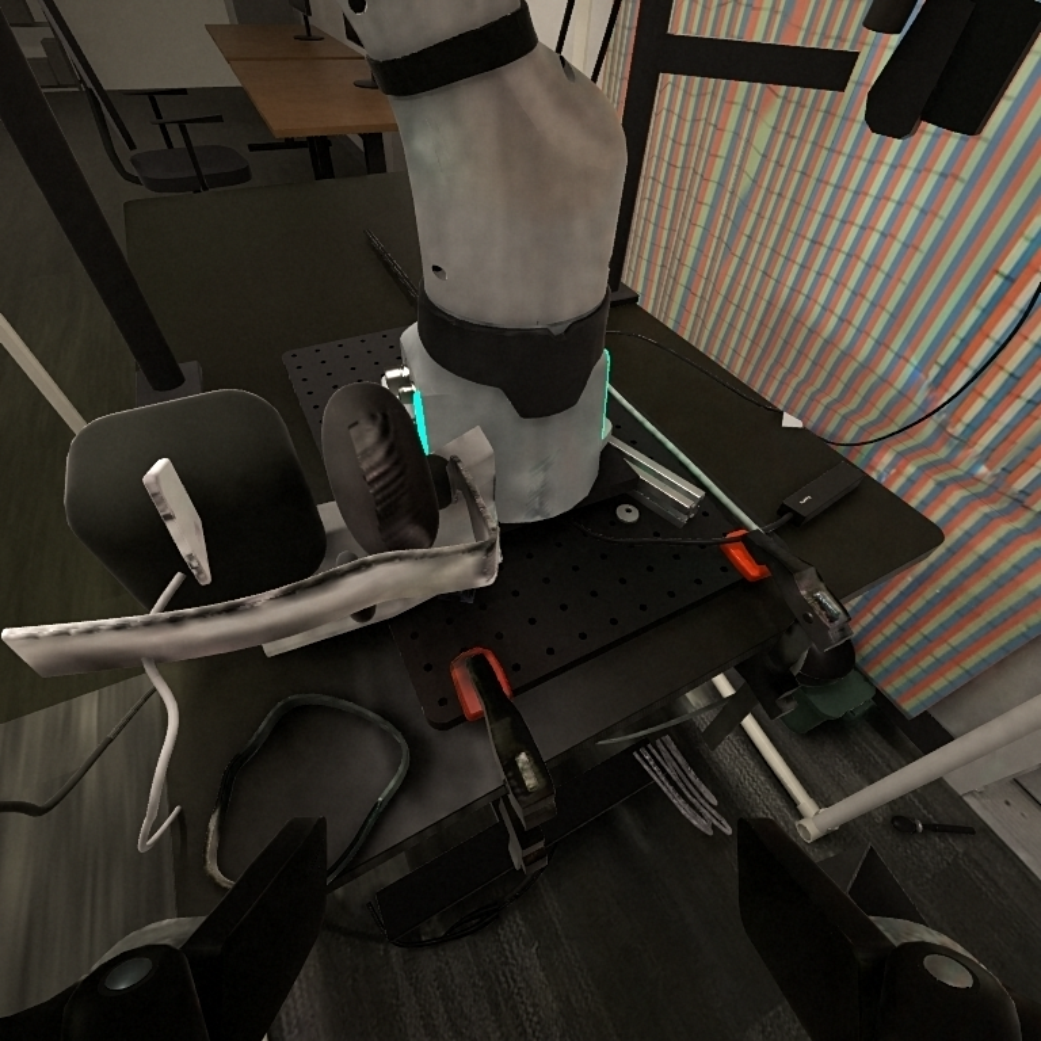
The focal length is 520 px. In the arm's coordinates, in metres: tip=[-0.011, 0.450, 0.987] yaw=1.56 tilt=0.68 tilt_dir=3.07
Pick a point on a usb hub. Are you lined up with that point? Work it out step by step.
Usb hub: pixel (823, 490)
Spot straight below the gripper: (493, 967)
Gap right in the image ≈ 0.271 m
Gap up in the image ≈ 0.295 m
Image right, in the arm's axes = (cos(yaw), sin(yaw)) = (cos(1.56), sin(1.56)) = (0.011, 1.000)
Image up, in the arm's axes = (-sin(yaw), cos(yaw)) = (-1.000, 0.011)
Move = gap right · image right + gap up · image up = 0.271 · (0.011, 1.000) + 0.295 · (-1.000, 0.011) = (-0.292, 0.274) m
Target = tip + move = (-0.011, 0.450) + (-0.292, 0.274) = (-0.303, 0.724) m
Distance to move = √((-0.292)² + 0.274²) = 0.400 m
Lined up (within 0.02 m)? 0.400 ≥ 0.02, so no
